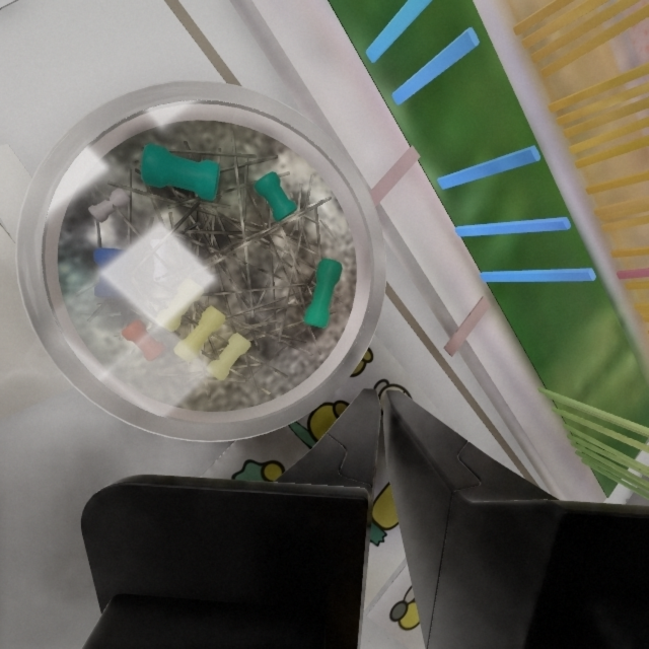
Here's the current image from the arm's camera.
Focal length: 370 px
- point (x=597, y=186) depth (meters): 0.124
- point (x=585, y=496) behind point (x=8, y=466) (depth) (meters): 0.062
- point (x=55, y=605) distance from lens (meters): 0.088
